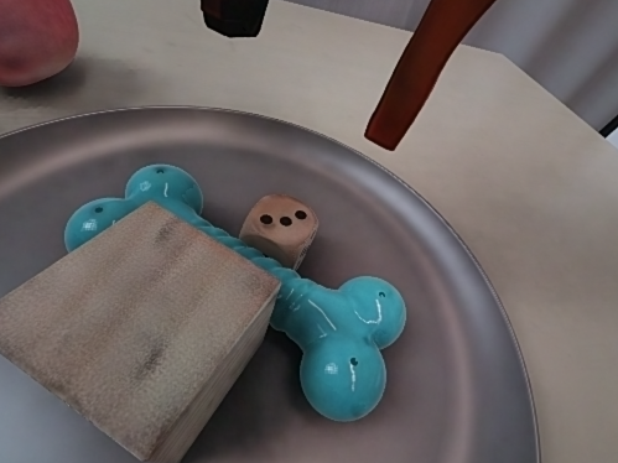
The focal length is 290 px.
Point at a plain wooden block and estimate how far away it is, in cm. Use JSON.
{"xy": [144, 346], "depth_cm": 6.4}
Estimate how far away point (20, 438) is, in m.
0.088
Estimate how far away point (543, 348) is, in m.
0.156
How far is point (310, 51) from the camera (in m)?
0.321
